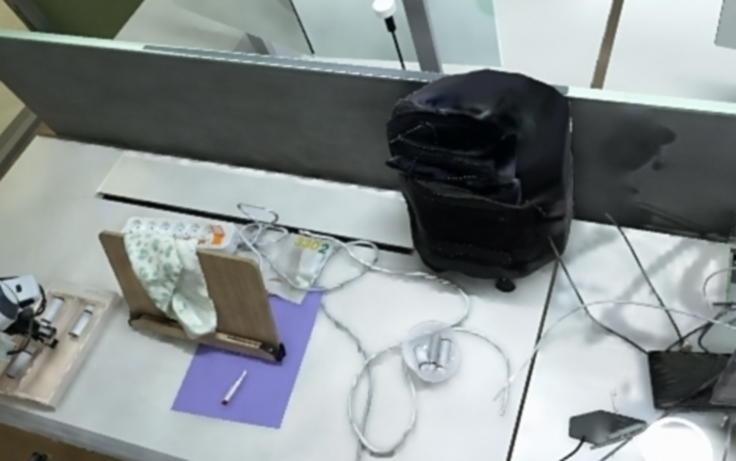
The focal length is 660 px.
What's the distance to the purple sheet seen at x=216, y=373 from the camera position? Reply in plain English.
5.0 ft from the camera.
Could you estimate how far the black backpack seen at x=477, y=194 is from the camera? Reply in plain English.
The depth is 3.9 ft.
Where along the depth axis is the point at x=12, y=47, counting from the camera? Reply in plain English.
5.8 ft, roughly.
